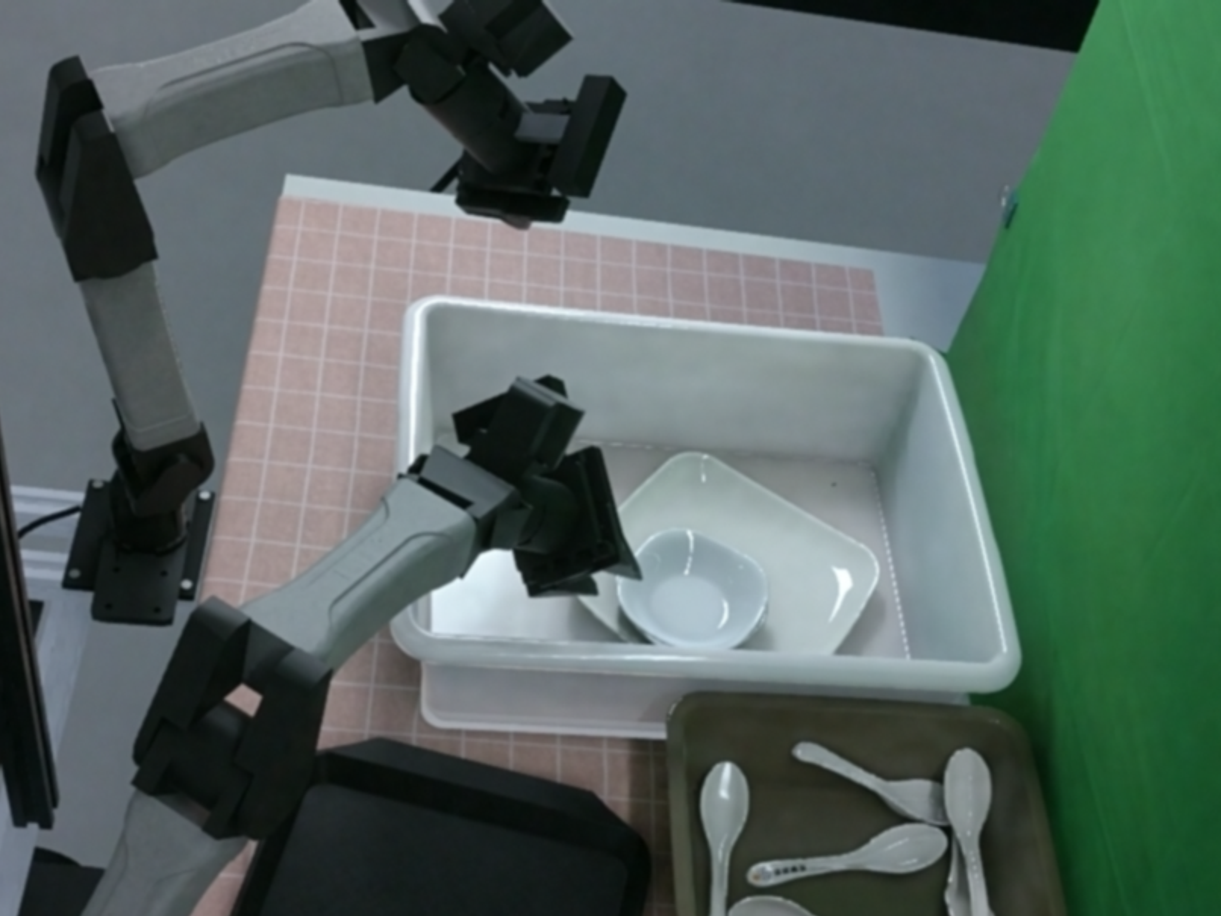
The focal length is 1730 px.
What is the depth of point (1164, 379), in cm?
126.5
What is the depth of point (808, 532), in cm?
162.2
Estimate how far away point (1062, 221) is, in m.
1.492
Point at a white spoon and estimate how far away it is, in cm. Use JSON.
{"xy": [902, 845], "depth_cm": 142.5}
